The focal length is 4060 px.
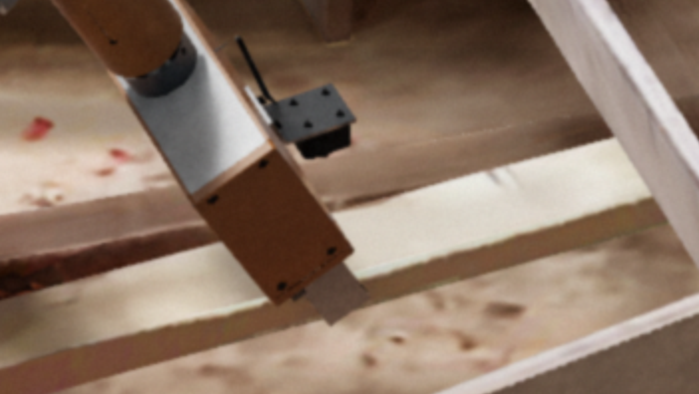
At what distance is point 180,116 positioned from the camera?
1.771 metres

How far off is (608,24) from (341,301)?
215 mm

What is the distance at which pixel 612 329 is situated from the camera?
1.622 meters

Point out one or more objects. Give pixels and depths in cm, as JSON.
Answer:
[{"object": "light wooden slat", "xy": [176, 325], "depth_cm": 186.8}]

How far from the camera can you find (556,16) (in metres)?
1.830

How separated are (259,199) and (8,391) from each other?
17.1cm

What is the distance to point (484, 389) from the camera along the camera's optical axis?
63.46 inches

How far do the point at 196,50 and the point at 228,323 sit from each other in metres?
0.156

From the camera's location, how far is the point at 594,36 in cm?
176.2

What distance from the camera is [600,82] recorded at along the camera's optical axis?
178.6cm

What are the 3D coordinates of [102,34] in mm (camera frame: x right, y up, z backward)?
(-106, 69, -1741)

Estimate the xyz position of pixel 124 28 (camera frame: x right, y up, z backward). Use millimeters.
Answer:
(-96, 72, -1739)

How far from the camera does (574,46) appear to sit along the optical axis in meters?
1.813

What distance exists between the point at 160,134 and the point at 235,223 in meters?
0.052

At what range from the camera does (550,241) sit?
6.371 feet
